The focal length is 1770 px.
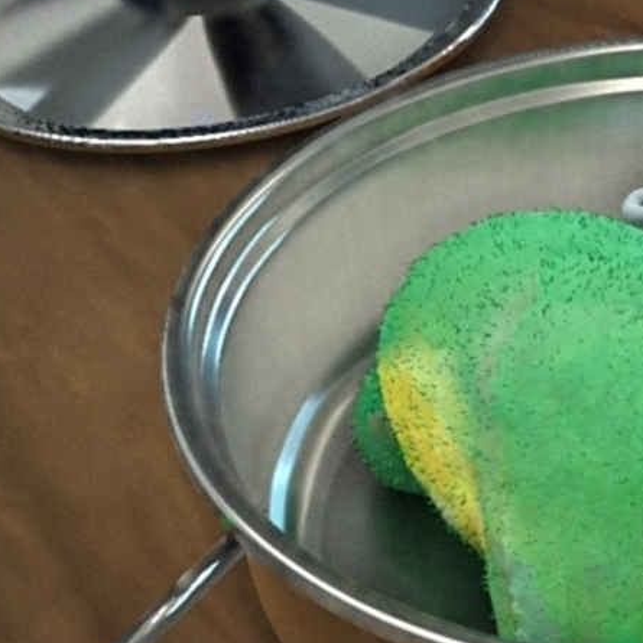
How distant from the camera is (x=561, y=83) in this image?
0.683 feet

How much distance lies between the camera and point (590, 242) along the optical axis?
163 mm

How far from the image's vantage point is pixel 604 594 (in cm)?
15.2

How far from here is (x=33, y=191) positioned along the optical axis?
0.256 m

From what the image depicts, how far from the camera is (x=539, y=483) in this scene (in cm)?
15.2

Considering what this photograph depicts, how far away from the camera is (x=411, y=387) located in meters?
0.163

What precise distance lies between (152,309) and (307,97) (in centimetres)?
5.1

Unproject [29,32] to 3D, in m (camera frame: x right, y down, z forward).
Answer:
(-0.047, -0.047, 0.288)

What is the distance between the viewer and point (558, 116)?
0.209 m

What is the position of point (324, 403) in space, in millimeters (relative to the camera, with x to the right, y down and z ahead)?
(0, 9, 205)

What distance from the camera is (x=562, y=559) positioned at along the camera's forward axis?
0.152 metres

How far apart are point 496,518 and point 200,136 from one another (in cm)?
11.2

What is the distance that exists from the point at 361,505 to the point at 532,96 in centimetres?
5.3
